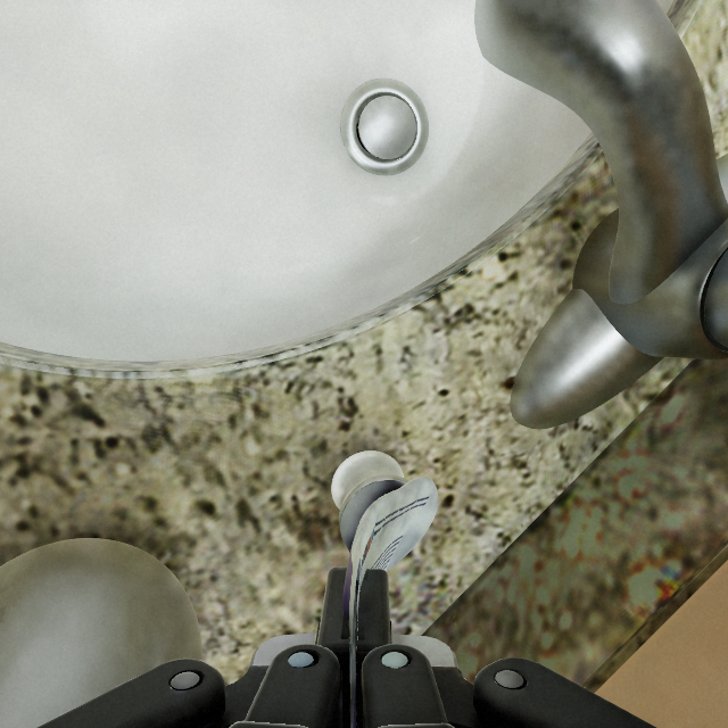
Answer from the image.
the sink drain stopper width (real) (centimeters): 3.6
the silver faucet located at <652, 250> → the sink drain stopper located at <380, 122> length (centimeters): 21.3
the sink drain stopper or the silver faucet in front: silver faucet
